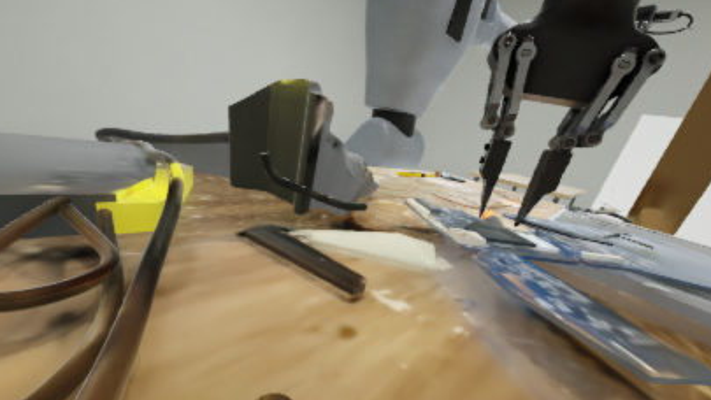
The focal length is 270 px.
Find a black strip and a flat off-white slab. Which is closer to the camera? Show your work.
Black strip: pixel (327, 267), depth ≈ 11.6 cm
Flat off-white slab: pixel (402, 253), depth ≈ 15.1 cm
Comparison: 11.6 < 15.1
Closer to the camera: black strip
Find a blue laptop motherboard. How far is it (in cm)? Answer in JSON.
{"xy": [494, 255], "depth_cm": 13.2}
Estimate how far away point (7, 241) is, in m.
0.08
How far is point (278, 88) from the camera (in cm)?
18.8
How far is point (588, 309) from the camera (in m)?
0.10
